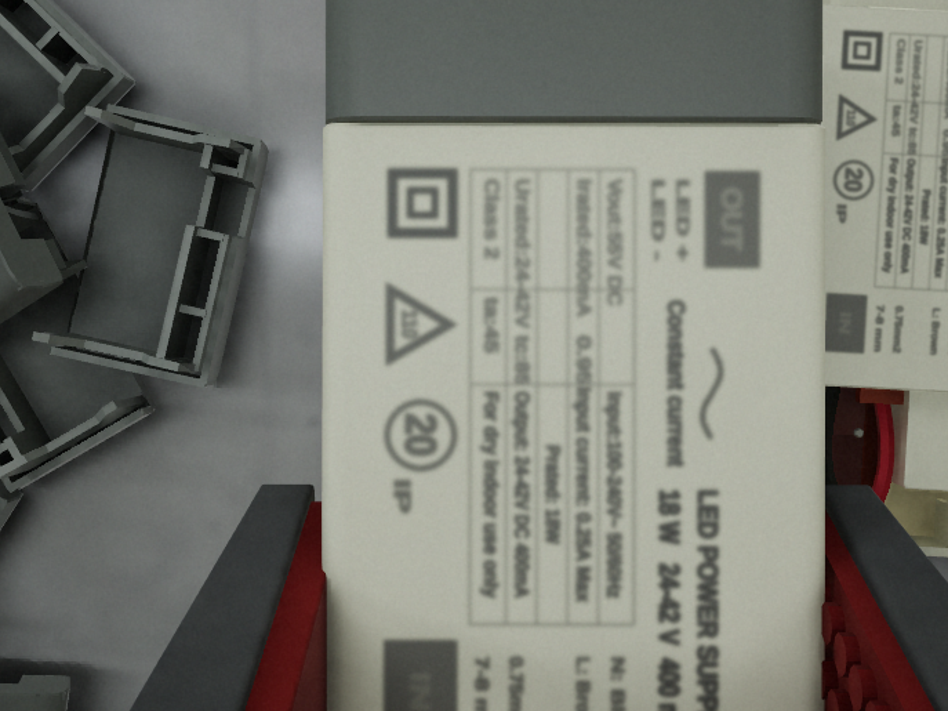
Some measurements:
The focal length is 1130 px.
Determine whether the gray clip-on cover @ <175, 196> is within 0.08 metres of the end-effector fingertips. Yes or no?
no

